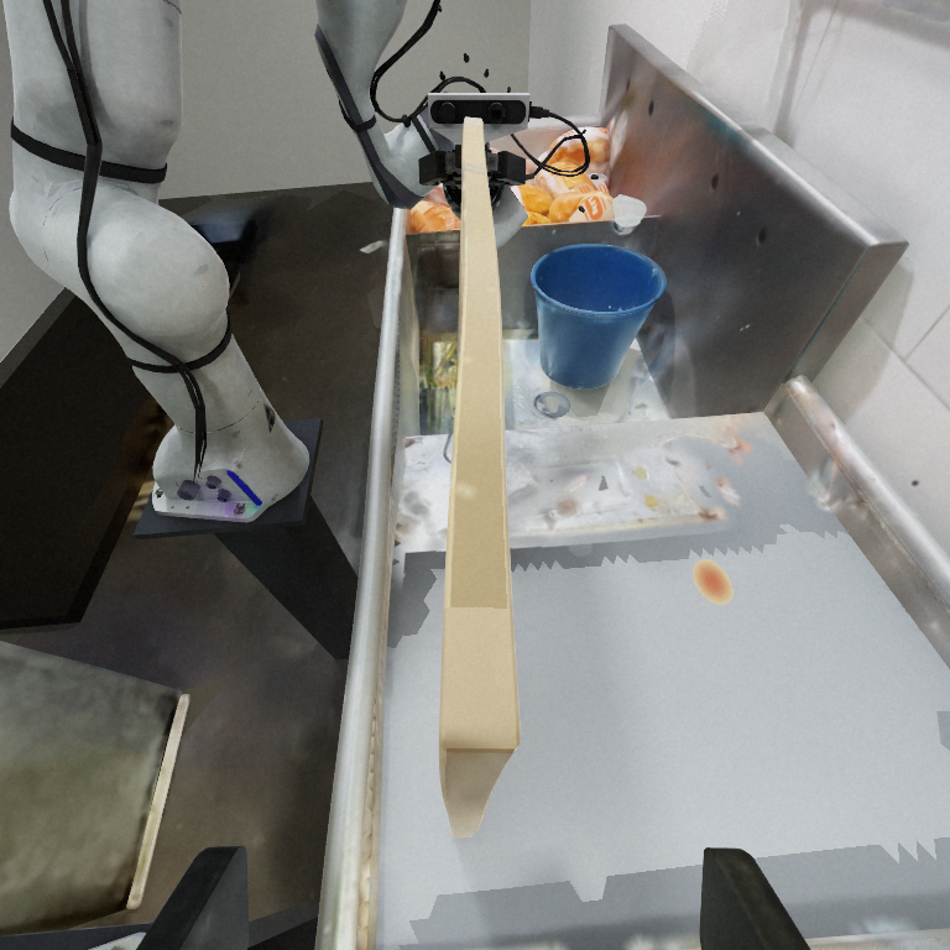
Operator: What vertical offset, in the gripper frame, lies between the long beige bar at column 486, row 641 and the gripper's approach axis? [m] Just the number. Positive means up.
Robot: +0.024
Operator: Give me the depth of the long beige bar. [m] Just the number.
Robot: 0.129
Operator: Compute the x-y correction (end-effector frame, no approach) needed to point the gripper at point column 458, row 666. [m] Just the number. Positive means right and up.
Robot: [-0.004, +0.020]
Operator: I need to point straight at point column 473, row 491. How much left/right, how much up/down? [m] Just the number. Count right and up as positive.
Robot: [+0.000, +0.062]
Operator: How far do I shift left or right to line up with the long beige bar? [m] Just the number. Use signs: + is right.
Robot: +0.004
